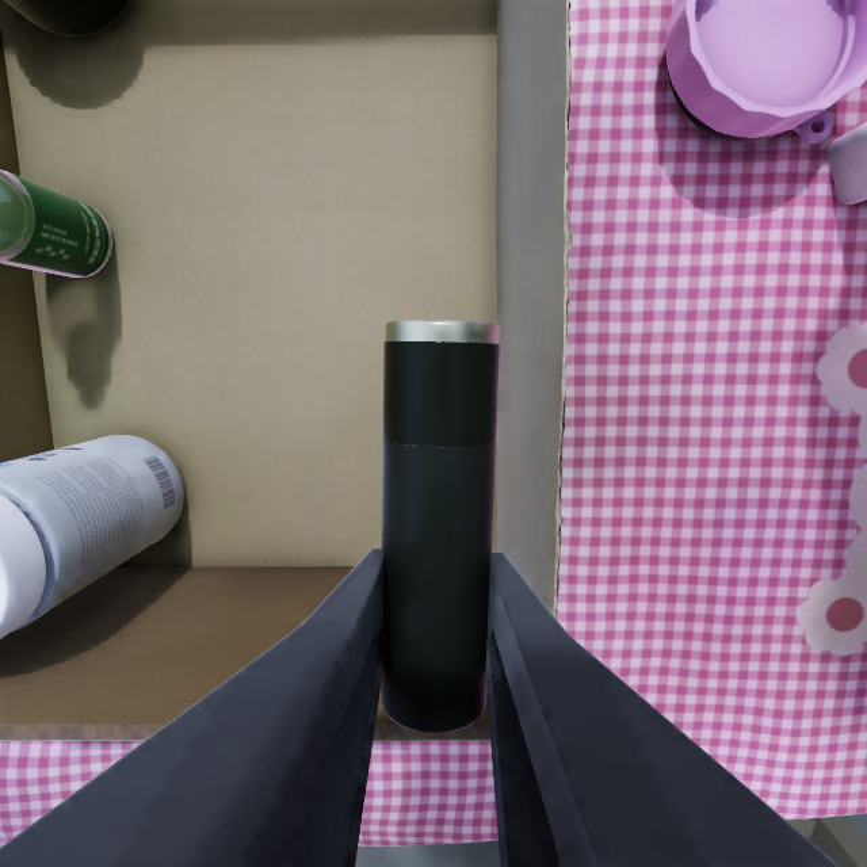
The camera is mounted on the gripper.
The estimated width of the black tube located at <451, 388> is 0.8 inches.
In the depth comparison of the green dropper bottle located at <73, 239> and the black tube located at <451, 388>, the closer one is the black tube.
